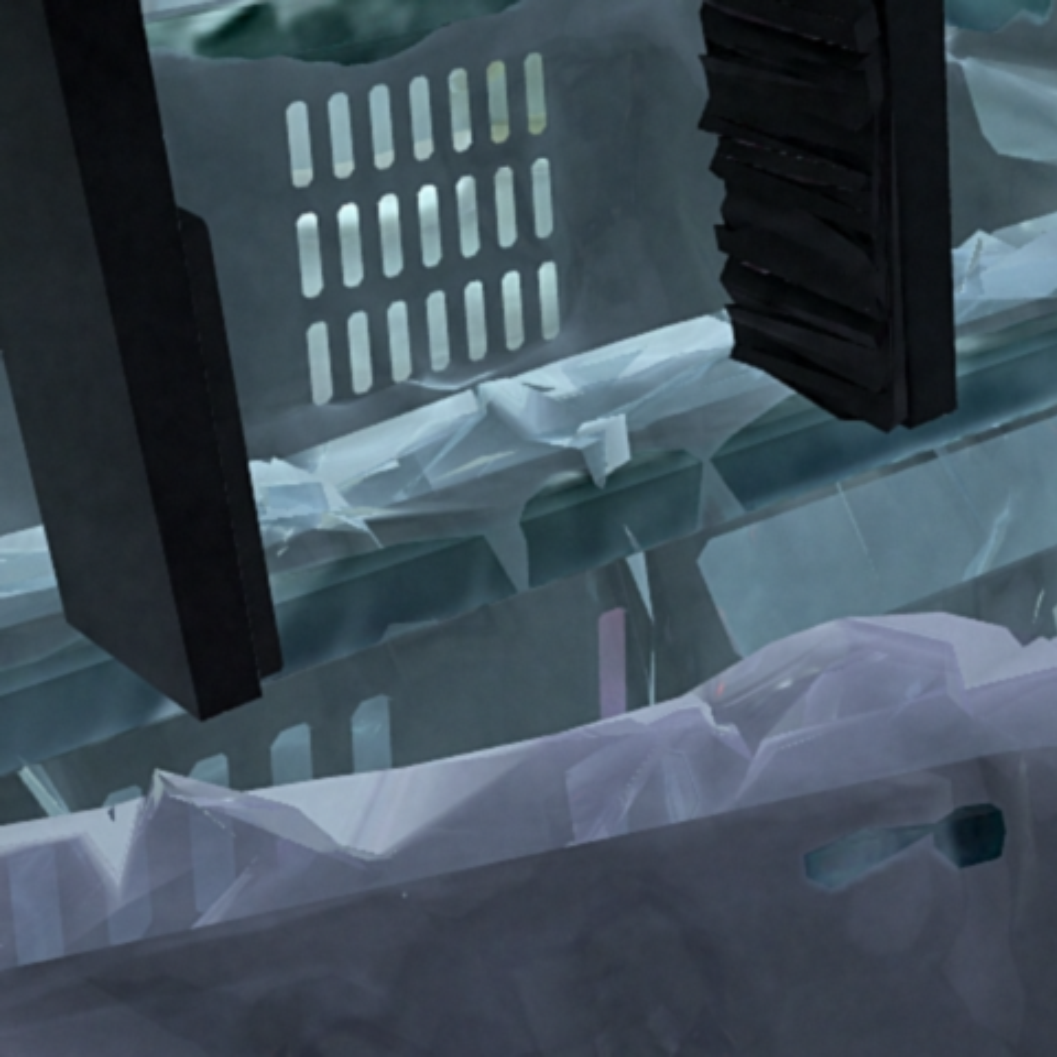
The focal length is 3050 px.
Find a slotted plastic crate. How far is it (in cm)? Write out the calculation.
Position in the image: (1016, 377)
Edges: (979, 334), (1010, 422)
Apparent size = √((1010 − 979)² + (422 − 334)²) = 93 px
Physical size ≈ 1.6 cm
Distance from the camera = focal length × physical size ÷ apparent size = 3050 × 1.6 ÷ 93 = 52.5 cm
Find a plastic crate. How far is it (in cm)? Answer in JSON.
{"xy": [842, 857], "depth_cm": 34.9}
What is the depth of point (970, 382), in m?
0.521
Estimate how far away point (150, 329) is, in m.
0.265
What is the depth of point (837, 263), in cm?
32.2
